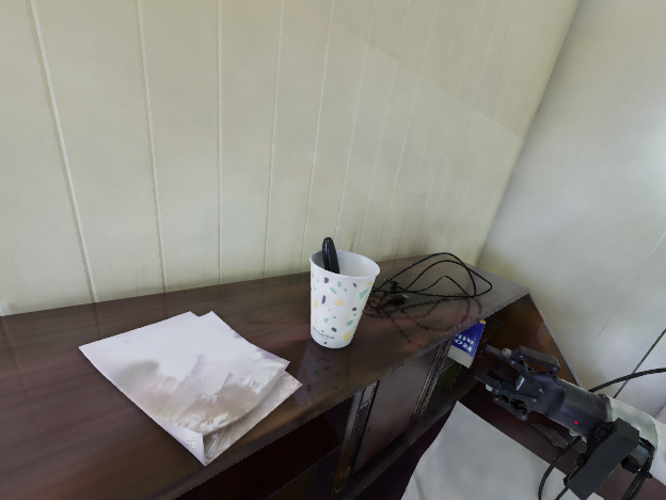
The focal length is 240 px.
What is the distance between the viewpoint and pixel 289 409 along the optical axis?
0.22 metres

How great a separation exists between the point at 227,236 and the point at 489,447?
2.155 ft

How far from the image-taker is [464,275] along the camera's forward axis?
655 millimetres

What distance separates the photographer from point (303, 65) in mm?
386

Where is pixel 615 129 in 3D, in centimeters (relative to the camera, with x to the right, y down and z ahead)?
(93.5, -39.8, 77.3)

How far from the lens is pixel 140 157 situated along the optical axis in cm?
31.3

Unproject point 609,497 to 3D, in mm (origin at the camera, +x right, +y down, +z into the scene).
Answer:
(504, 450, 422)

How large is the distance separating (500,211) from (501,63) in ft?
1.90

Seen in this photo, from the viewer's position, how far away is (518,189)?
991 millimetres

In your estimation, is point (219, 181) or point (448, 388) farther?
point (448, 388)

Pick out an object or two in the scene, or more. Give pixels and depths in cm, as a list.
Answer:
- white patterned cup (332, 319): 28.9 cm
- black cable (395, 297): 44.9 cm
- white paper (174, 360): 25.1 cm

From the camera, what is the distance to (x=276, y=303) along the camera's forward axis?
0.38 metres

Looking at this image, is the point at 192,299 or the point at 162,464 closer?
the point at 162,464

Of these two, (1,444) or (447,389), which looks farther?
(447,389)

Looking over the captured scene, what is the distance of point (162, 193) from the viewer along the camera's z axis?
1.117ft

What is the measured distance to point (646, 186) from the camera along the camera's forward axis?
0.73 meters

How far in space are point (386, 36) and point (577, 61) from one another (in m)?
0.89

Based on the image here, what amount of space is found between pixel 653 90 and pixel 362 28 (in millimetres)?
971
